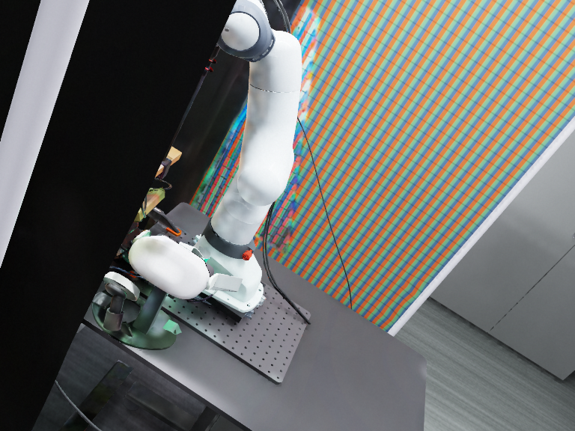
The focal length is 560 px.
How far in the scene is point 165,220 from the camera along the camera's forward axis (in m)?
1.542

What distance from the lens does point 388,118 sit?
1948 mm

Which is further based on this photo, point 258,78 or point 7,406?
point 258,78

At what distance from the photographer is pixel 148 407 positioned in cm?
199.6

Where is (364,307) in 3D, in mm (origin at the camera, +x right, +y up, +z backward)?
(315, -376, -2290)

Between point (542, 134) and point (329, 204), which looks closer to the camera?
point (542, 134)

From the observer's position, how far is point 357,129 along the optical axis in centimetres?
199.2

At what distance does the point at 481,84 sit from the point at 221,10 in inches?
59.74

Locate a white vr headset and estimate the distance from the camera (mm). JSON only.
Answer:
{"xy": [172, 263], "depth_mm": 1139}

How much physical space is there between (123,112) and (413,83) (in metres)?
1.491

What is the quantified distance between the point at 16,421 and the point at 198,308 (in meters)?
0.603

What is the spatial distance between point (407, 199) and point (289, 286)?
0.645 metres

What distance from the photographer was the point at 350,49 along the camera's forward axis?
6.194 feet

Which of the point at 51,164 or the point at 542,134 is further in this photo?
the point at 542,134

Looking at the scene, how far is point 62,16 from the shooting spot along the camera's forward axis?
0.398 metres

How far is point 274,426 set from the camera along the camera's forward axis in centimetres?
122.3

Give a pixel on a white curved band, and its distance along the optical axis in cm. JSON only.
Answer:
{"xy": [130, 293], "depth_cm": 121.7}

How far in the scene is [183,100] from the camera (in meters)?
0.542

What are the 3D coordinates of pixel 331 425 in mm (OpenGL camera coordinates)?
(102, -487, -1307)
